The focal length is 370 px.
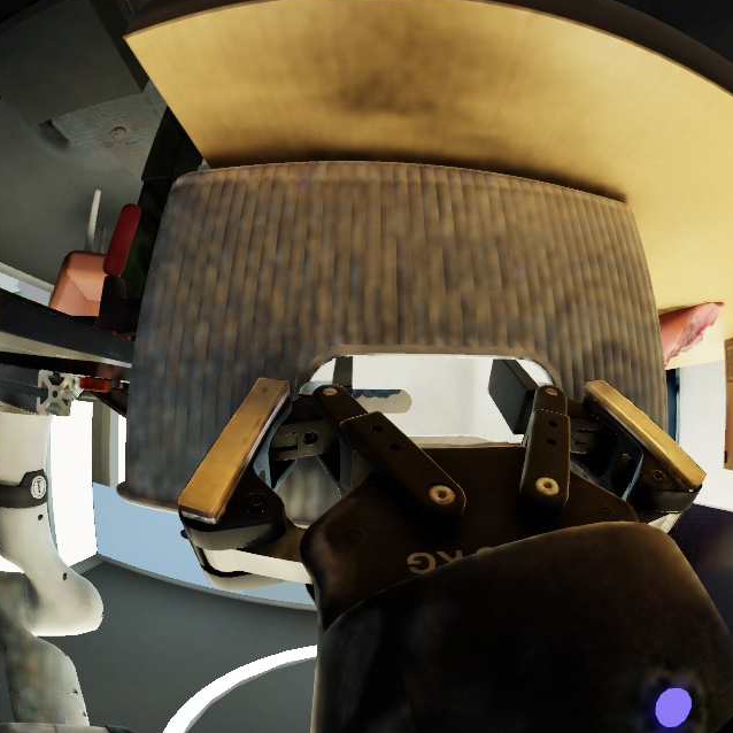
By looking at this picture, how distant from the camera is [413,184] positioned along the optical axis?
0.15 m

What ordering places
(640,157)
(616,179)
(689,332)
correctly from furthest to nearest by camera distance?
(689,332) > (616,179) > (640,157)

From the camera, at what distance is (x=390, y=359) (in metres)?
0.51

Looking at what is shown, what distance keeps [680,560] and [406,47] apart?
5.98 inches

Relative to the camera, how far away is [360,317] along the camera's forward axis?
14.3 centimetres

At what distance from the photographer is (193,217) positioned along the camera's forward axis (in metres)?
0.15

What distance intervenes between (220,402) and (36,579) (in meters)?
0.55

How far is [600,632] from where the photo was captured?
27mm

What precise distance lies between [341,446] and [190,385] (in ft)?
0.24

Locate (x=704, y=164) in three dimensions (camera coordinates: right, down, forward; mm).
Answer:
(179, -99, 113)

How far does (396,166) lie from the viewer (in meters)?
0.15

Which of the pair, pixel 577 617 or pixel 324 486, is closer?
pixel 577 617

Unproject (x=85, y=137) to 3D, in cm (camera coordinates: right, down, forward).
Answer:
(-100.8, -80.8, 86.4)

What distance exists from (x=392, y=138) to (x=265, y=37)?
0.245ft

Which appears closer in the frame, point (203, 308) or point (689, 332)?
point (203, 308)

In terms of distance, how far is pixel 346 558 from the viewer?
6.7 cm

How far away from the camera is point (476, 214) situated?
15.2cm

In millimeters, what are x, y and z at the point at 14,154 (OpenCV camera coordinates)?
(-1421, -828, 811)

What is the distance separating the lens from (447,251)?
148 millimetres

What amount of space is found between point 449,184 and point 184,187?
0.13m

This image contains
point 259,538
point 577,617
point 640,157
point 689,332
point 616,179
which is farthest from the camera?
point 689,332

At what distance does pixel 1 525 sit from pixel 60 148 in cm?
137.3

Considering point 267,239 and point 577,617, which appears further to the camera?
point 267,239
